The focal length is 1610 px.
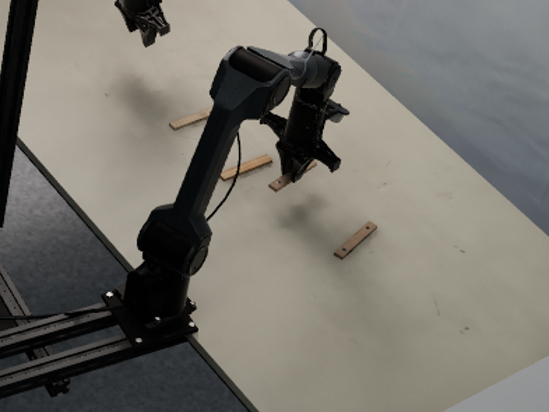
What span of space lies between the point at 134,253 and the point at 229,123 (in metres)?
0.389

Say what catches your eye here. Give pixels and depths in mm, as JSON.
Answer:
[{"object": "brown wooden stick", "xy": [252, 165], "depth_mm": 2842}]

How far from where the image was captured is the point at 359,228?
278.2 centimetres

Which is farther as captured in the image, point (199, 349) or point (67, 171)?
point (67, 171)

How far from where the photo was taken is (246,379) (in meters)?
2.486

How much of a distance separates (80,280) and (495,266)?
1174mm

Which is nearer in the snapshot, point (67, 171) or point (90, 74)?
point (67, 171)

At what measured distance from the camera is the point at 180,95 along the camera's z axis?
9.713ft

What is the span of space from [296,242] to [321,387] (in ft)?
1.048

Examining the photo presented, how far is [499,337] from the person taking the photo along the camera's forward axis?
8.687 feet

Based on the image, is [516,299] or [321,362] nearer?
[321,362]

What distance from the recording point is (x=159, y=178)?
2.787 m

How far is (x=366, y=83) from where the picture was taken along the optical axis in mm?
3085

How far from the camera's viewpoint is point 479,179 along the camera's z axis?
9.623ft

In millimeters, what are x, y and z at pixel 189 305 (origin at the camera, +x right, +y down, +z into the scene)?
(-133, 155, 2517)

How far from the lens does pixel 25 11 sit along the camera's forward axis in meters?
2.366

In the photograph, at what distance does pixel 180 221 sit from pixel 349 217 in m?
0.481

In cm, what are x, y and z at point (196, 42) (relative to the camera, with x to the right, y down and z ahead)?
(-15.0, -31.3, 308.5)
